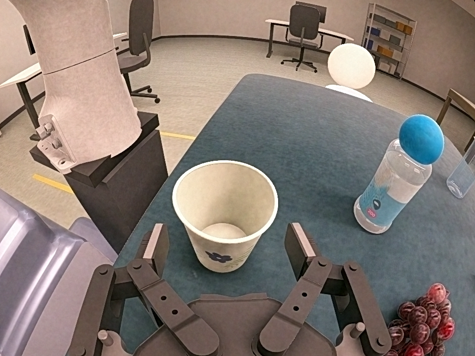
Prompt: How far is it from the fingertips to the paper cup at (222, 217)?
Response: 6.7cm.

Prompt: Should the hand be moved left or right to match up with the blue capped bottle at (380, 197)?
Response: Right.

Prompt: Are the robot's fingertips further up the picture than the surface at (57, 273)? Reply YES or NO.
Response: YES.

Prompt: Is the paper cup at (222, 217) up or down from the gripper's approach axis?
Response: Down.

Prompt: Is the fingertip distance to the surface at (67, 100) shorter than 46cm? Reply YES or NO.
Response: YES.

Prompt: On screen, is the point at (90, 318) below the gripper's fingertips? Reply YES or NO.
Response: YES.

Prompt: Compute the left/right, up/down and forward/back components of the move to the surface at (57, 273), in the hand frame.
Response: Left 23.1cm / down 11.5cm / forward 3.4cm.

